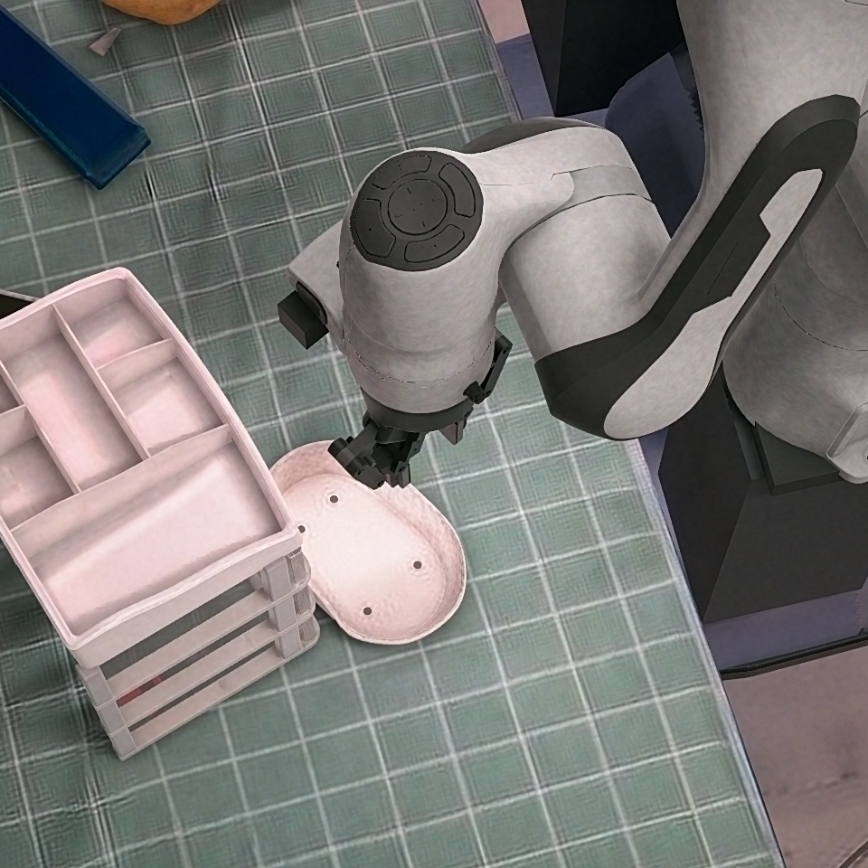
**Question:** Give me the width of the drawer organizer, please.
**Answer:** Around 0.16 metres.

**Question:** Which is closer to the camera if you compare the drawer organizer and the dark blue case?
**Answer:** The drawer organizer.

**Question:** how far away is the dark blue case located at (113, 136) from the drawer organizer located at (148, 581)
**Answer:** Around 0.43 metres.

